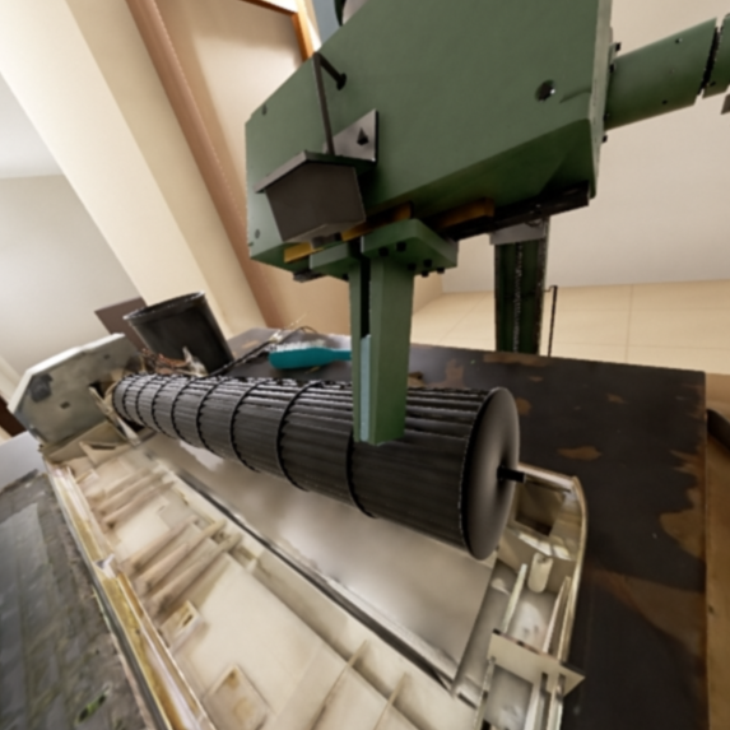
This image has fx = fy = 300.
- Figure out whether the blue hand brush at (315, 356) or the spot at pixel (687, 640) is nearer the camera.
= spot at pixel (687, 640)
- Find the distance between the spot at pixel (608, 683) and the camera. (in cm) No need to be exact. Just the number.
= 15
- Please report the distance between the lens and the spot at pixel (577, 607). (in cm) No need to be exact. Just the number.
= 19
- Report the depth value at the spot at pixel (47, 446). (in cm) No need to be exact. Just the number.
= 50
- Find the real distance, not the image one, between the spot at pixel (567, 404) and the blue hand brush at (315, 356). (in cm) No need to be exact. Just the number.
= 49
